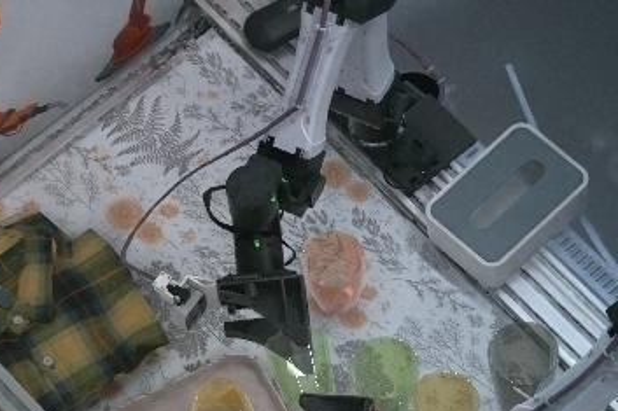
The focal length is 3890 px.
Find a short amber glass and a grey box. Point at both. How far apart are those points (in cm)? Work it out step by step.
Short amber glass: pixel (224, 410), depth ≈ 465.0 cm
Grey box: pixel (554, 221), depth ≈ 476.4 cm
Offset in the image plane ≈ 46.7 cm
Depth offset = 476.4 - 465.0 = 11.4 cm
Distance = √(offset in the image plane² + depth offset²) = √(46.7² + 11.4²) = 48.1 cm
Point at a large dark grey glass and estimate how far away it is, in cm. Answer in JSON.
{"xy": [510, 359], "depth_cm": 467.2}
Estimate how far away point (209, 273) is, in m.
4.840
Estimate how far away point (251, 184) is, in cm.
448.8
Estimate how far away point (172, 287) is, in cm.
452.8
